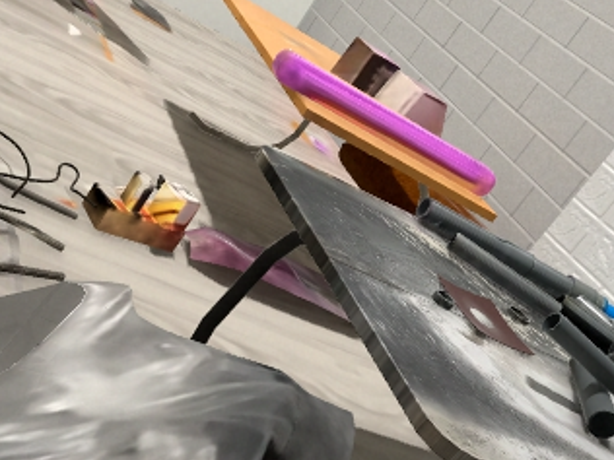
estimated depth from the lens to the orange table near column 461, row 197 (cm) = 146
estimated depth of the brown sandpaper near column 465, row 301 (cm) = 96
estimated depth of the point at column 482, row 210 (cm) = 148
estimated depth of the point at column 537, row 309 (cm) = 109
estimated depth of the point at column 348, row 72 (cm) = 161
